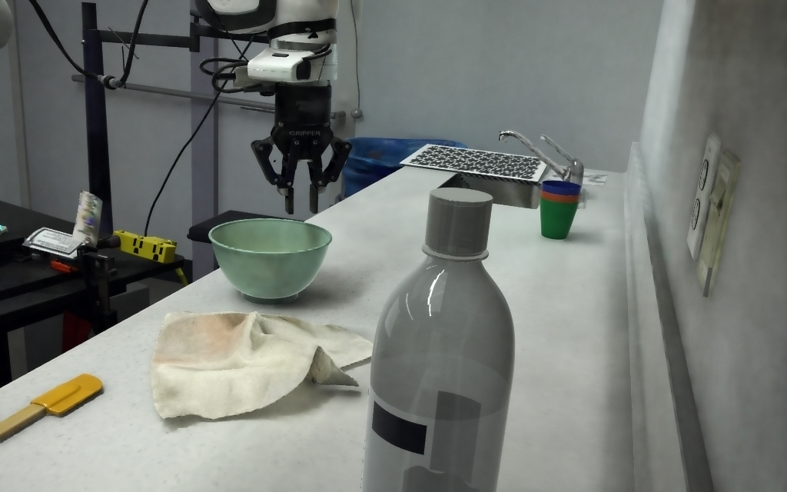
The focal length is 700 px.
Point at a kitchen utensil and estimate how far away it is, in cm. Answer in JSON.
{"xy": [84, 387], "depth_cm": 69.8}
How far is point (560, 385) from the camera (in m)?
0.791
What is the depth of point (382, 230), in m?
1.355
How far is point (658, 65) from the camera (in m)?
1.767
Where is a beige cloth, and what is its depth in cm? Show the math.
Pixel: (214, 384)
Edge pixels: (151, 364), (343, 366)
Span in pixels = √((343 − 151)² + (366 − 364)²) = 192 px
Physical span ≈ 21.1 cm
Depth = focal length × physical span / span in pixels = 700 × 21.1 / 192 = 76.9 cm
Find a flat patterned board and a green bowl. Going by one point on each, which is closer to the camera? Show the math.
Flat patterned board: at (431, 160), depth ≈ 209.0 cm
Green bowl: at (252, 262), depth ≈ 89.3 cm
Compare the depths: 89.3 < 209.0
Answer: green bowl
